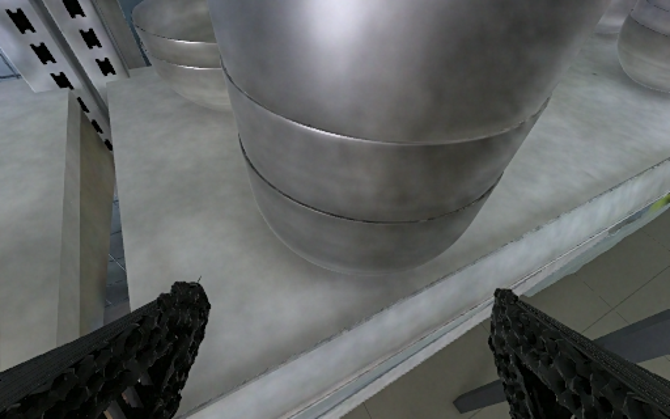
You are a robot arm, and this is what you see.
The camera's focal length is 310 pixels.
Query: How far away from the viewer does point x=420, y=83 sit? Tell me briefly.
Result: Roughly 7.3 cm from the viewpoint.
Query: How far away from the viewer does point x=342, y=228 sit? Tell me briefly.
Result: Roughly 11.9 cm from the viewpoint.
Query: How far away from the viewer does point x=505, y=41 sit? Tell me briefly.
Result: Roughly 6.7 cm from the viewpoint.
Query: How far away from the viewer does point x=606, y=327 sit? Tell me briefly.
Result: Roughly 132.9 cm from the viewpoint.
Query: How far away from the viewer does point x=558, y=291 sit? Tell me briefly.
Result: Roughly 142.7 cm from the viewpoint.
